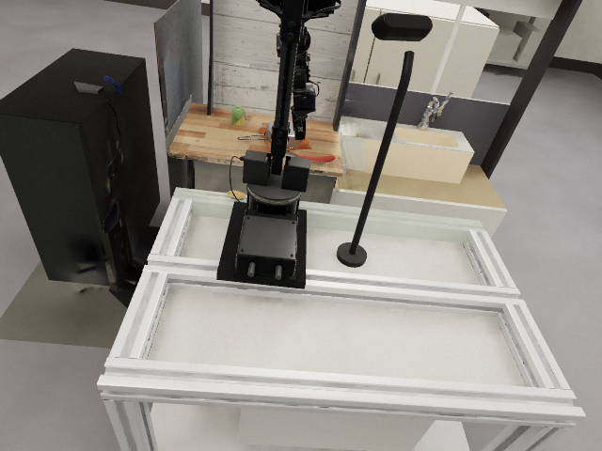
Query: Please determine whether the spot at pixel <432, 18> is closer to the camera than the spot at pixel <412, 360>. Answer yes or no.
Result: no
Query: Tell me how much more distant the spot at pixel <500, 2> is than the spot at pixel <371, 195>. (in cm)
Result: 23.1
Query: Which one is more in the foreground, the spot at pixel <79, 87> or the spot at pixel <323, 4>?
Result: spot at pixel <323, 4>
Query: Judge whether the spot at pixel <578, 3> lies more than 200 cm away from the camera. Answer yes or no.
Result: no
